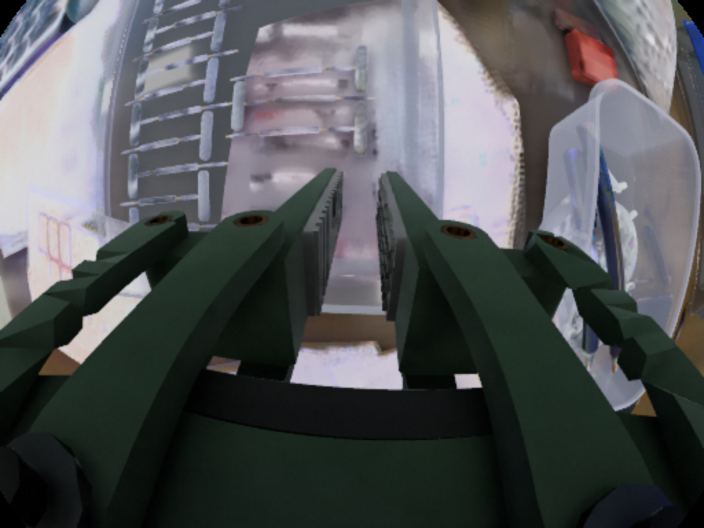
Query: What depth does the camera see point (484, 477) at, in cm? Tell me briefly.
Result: About 1.5 cm from the camera.
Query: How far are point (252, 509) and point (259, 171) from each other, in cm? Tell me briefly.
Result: approx 16.0 cm
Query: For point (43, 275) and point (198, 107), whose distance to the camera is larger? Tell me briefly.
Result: Point (43, 275) lies farther out.
